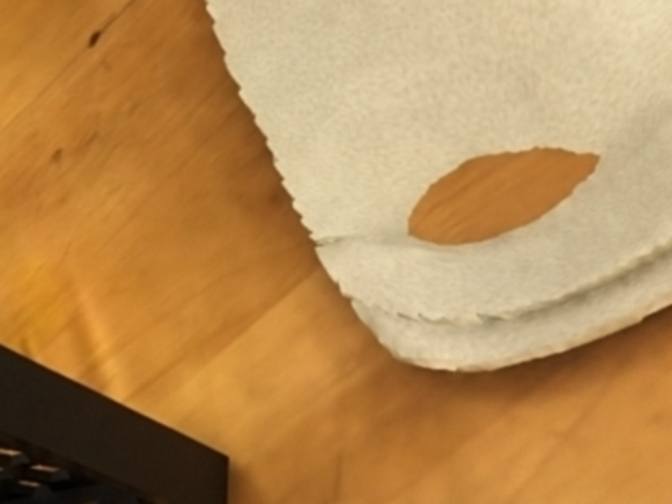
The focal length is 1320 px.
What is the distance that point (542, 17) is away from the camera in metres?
0.381

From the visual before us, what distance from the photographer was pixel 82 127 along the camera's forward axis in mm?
476

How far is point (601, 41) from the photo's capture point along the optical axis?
36.9 cm

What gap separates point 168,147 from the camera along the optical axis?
44.8 cm

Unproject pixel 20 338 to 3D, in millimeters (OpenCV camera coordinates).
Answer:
(-109, 30, 450)

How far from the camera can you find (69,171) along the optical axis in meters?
0.471

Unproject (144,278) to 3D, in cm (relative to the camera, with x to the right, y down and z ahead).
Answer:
(-6.3, 0.9, 43.0)

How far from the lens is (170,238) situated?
16.96 inches

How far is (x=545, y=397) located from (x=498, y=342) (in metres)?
0.020

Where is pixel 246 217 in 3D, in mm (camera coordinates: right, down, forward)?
(-28, -11, 417)

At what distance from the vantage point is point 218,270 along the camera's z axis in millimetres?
414

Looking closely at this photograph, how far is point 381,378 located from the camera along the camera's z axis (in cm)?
36.6

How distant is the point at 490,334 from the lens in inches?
13.16
